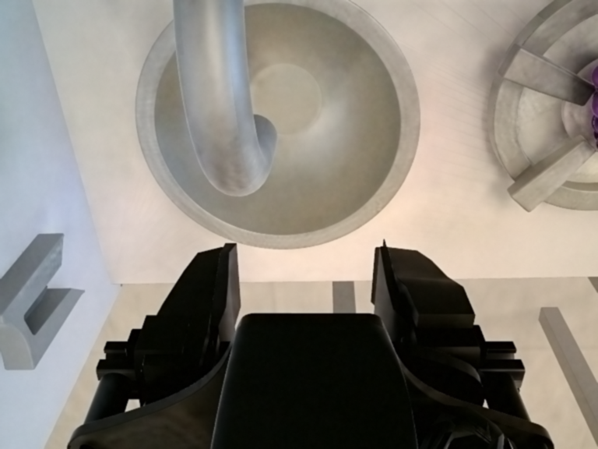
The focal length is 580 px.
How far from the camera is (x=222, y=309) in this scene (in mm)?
142

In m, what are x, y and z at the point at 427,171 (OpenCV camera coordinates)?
(0.077, -0.031, 0.346)

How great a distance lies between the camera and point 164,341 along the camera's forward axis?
0.131 meters

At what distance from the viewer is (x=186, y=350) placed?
0.130m

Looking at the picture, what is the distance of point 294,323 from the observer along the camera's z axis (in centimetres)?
10.3

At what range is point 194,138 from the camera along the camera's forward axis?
0.543 feet

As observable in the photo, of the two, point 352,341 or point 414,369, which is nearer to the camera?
point 352,341

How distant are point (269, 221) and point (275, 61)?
0.103 metres

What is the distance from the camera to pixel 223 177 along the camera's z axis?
0.572 ft

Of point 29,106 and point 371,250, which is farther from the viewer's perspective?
point 371,250

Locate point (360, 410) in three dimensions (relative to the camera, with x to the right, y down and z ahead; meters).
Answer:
(0.009, 0.027, 0.085)

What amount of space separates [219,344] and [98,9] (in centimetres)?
23.2

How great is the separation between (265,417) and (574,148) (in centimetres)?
27.9

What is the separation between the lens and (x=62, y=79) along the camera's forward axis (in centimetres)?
32.5

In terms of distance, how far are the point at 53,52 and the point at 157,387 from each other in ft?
0.819

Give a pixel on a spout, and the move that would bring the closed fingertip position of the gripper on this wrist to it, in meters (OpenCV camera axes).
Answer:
(219, 126), offset (-0.024, -0.040, -0.019)

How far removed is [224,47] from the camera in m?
0.151

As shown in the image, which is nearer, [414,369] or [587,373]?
[414,369]
